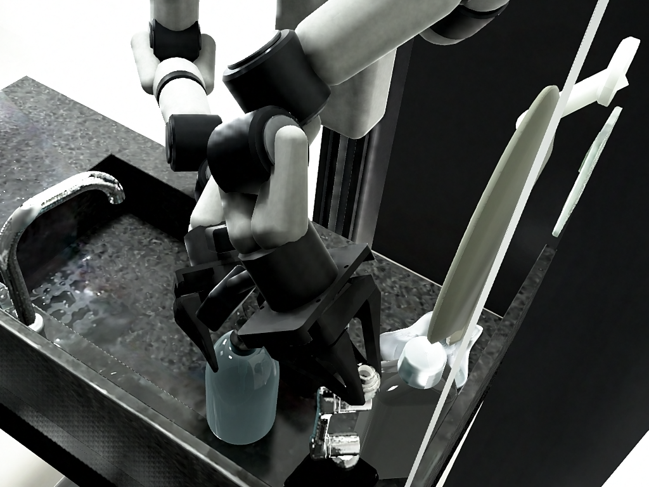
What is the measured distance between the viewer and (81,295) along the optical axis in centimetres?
107.2

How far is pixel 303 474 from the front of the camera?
707mm

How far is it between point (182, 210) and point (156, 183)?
5.6 centimetres

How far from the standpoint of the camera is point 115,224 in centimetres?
117.4

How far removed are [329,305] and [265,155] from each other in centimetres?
11.0

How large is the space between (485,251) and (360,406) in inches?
7.45

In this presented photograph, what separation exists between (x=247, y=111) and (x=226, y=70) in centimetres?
3.6

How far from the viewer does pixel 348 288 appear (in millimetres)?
525

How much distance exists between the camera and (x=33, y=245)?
1065 millimetres

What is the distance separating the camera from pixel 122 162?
1123mm

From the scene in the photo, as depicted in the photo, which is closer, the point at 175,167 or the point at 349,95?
the point at 175,167

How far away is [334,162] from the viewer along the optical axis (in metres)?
1.34

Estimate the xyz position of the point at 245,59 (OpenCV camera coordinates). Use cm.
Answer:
(-5.5, -12.8, 51.2)

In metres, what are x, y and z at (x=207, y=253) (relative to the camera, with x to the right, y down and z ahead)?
(-0.119, 0.010, 0.748)

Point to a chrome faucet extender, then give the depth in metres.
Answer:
[319,440], 0.605 metres

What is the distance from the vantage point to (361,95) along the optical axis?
104.5cm

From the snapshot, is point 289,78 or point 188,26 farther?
point 188,26

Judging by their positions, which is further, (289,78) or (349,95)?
(349,95)
